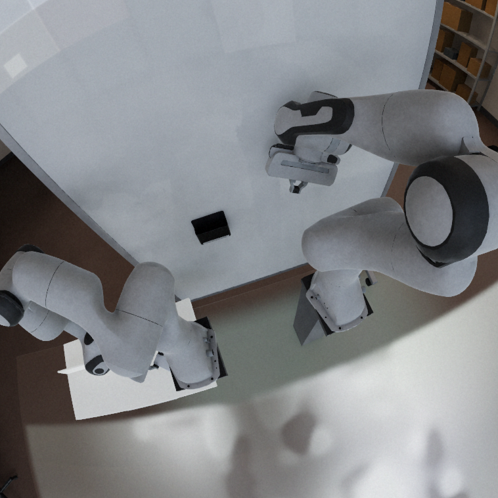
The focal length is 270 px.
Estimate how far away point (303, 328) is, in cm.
124.2
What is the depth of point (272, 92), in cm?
57.6
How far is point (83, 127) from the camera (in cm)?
52.9
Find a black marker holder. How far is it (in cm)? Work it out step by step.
Pixel: (203, 226)
Edge pixels: (195, 233), (227, 222)
Apparent size = √((227 - 195)² + (233 - 222)²) = 34 px
True size ≈ 13.1 cm
Distance from the camera = focal length × true size / apparent size = 270 × 13.1 / 34 = 104.0 cm
